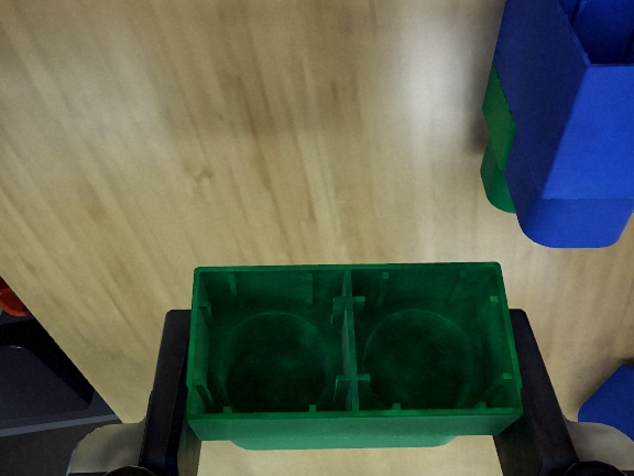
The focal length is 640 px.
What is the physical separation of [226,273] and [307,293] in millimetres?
18

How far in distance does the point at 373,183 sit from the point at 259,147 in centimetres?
4.6

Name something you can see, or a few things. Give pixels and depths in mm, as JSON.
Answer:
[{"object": "green toy brick", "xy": [291, 349], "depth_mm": 160}]

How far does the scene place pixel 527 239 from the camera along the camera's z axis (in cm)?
26.5

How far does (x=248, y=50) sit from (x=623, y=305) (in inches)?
8.32

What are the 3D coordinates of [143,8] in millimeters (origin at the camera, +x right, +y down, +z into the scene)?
(-51, -68, 189)

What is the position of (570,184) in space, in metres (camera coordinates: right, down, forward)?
(0.061, -0.013, 0.156)

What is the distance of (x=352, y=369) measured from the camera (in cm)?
12.2

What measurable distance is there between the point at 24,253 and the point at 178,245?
0.219ft

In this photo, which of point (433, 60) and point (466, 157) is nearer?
point (433, 60)

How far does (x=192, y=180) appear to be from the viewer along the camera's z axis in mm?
239

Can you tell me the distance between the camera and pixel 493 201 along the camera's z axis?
0.21 metres

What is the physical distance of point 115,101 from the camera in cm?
21.3

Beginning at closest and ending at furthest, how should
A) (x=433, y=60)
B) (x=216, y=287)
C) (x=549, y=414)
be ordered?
(x=549, y=414) < (x=216, y=287) < (x=433, y=60)

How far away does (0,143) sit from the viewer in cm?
22.6

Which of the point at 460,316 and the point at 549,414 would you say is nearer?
the point at 549,414

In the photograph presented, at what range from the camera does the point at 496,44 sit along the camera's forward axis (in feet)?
0.64

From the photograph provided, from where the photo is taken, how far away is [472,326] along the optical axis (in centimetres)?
14.4
